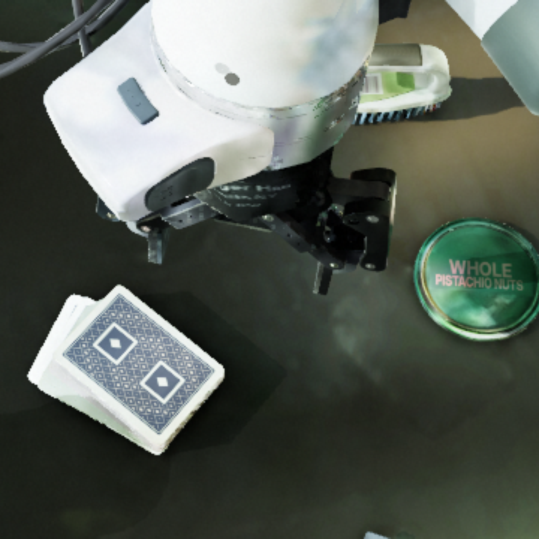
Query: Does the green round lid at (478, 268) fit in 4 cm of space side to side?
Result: No
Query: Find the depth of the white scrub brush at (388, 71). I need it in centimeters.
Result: Somewhere near 75.4 cm.
